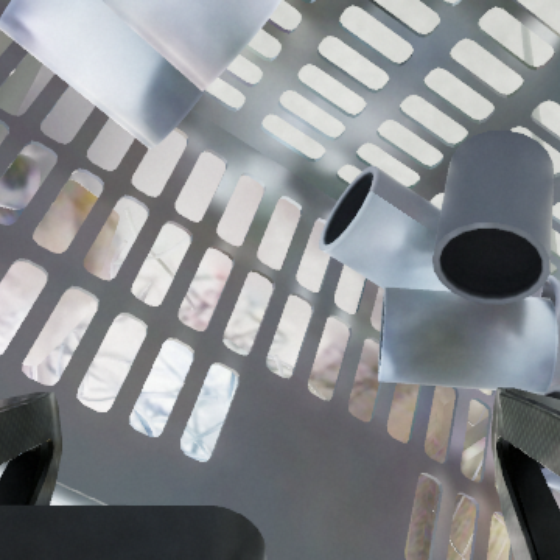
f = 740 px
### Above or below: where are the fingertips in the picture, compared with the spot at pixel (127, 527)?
above

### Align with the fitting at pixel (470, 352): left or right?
right

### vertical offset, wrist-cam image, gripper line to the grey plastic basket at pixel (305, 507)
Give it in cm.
8.3 cm down

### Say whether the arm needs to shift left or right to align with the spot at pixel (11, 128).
left

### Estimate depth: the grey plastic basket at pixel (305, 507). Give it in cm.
26.5 cm

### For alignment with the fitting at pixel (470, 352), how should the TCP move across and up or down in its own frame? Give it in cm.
6.7 cm right / 3.6 cm down

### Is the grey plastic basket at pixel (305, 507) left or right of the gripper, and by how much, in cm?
0.5 cm right

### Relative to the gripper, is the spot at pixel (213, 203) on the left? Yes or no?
yes

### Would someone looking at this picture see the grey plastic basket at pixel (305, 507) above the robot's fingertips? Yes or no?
no

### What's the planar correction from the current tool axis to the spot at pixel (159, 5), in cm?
4.1 cm left / 8.6 cm up

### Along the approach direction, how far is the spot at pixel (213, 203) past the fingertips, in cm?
15.9 cm

